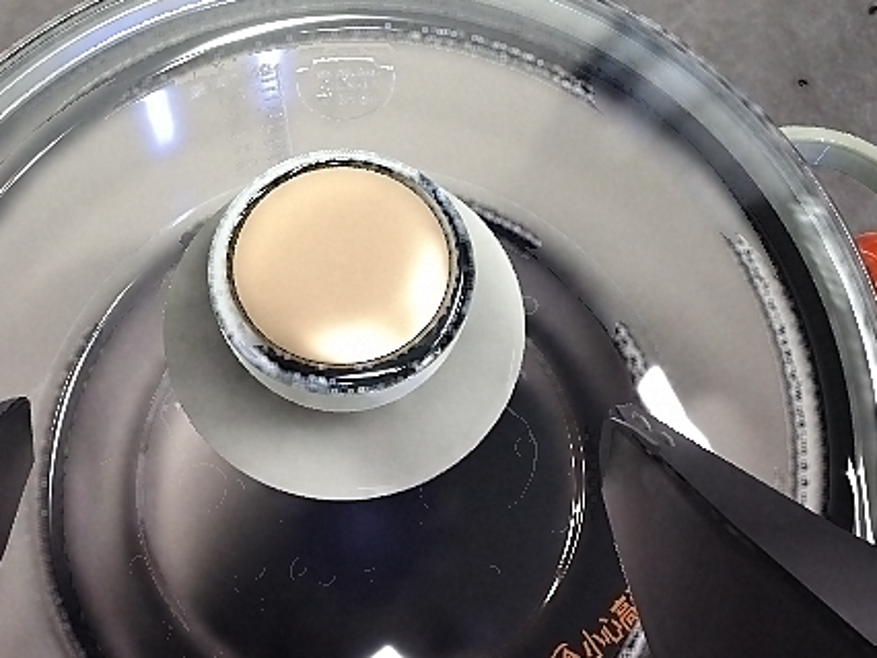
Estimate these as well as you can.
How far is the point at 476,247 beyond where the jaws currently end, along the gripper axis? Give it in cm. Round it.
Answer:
7 centimeters.
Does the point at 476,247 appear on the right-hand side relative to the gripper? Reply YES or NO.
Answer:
YES.
